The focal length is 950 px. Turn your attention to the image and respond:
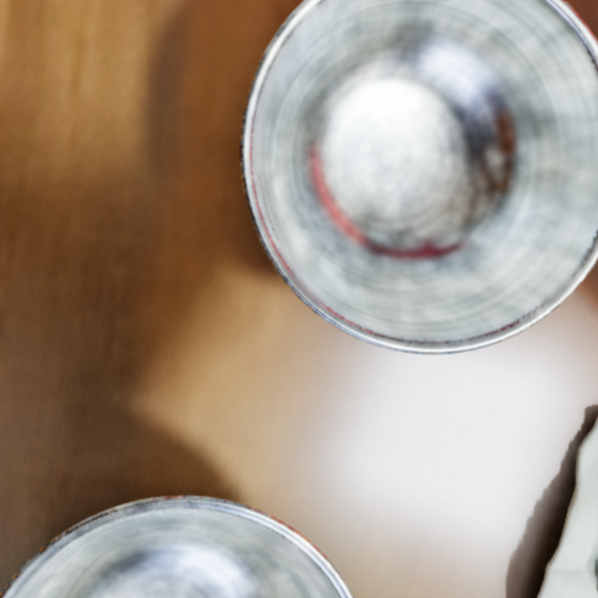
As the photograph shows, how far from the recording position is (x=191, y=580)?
0.324m

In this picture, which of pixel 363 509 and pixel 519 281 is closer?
pixel 519 281

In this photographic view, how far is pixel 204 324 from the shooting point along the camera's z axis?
12.89 inches

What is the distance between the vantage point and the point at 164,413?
32.7 cm

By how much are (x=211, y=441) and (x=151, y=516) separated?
0.130 feet

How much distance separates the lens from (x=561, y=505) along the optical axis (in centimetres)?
36.3

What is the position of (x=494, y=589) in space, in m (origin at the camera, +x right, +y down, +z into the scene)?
(0.071, 0.106, 0.360)

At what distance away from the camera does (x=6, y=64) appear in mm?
305

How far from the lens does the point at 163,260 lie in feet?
1.057

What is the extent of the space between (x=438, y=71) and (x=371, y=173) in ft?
0.133

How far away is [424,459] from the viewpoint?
1.147 feet

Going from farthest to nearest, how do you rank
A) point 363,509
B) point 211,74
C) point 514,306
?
point 363,509
point 211,74
point 514,306

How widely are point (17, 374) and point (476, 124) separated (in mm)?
176

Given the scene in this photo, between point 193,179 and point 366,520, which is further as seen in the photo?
point 366,520

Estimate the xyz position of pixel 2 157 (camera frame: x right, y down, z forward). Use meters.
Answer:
(-0.098, -0.047, 0.307)

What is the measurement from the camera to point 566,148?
1.017ft

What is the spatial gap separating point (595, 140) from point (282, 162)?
97mm

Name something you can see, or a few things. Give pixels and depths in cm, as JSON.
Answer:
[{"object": "steel bowl", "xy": [424, 194], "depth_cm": 32.9}]
